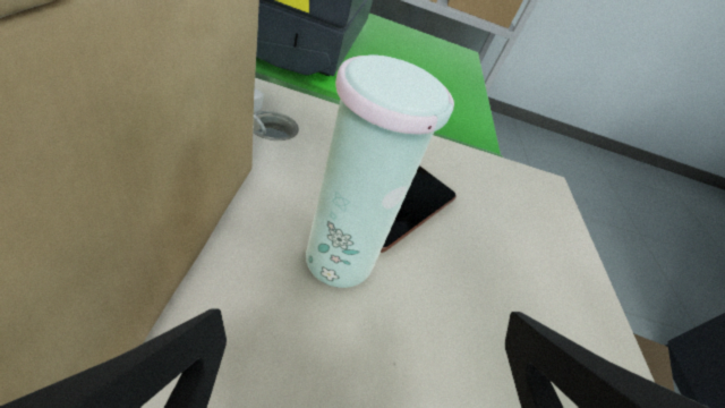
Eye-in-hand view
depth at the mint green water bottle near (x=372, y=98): 0.209 m
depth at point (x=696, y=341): 1.266 m
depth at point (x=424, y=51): 0.973 m
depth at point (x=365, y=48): 0.873 m
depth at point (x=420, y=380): 0.300 m
